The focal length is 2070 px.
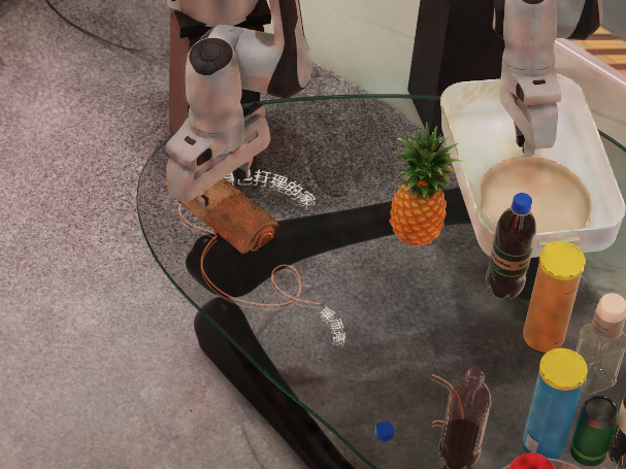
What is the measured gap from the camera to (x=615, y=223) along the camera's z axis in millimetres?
3405

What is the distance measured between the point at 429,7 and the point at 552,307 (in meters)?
0.94

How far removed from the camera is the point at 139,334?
12.356 ft

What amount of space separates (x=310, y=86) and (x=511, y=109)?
771 mm

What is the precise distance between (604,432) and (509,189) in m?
0.57

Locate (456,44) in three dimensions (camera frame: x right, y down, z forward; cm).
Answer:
(27.3, -36.1, 393.6)

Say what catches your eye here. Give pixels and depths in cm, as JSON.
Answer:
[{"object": "pineapple", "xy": [426, 216], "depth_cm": 337.1}, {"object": "dark bottle", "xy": [515, 232], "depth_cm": 324.5}, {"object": "dark green drink can", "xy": [592, 449], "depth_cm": 313.8}, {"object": "clear bottle", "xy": [601, 363], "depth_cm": 319.9}, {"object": "orange chips can", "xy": [555, 263], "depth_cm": 317.7}, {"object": "blue canister", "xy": [541, 432], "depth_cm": 312.8}]

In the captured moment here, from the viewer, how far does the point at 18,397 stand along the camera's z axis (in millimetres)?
3659

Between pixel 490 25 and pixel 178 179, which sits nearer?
pixel 178 179

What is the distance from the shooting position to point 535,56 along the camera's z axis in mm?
3389

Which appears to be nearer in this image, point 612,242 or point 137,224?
point 612,242

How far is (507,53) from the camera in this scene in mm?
3411

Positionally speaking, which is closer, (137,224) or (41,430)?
(41,430)

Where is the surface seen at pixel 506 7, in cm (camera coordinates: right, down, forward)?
(31.7, -37.1, 338.2)

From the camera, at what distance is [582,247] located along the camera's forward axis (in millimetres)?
3436

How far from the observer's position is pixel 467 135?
11.830ft

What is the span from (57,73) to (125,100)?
0.507 feet

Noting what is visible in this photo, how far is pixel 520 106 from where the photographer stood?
3461mm
